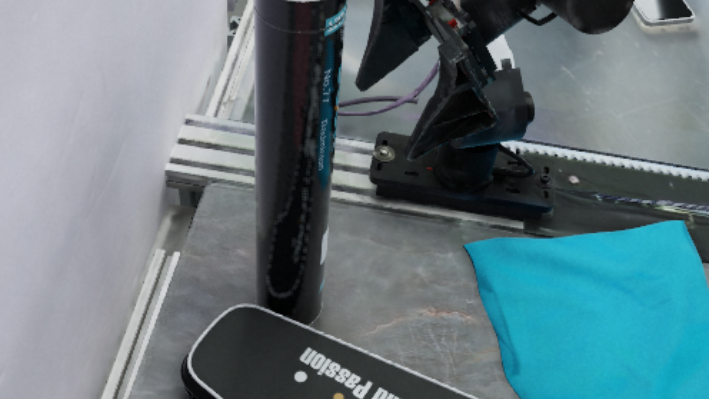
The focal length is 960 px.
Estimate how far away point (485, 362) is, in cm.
90.5
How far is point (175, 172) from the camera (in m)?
1.03
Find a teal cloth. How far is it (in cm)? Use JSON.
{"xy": [618, 338], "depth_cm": 92.8}
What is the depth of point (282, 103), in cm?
69.9
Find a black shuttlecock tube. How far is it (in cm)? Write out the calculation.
Position in the image: (302, 122)
Endpoints: (254, 149), (334, 154)
Size in the image = sqrt((334 - 254)^2 + (154 - 149)^2) = 80 px
Real size: about 6.3 cm
Distance from the camera = focal length * real size / size in the image = 960 * 6.3 / 80 = 75.6 cm
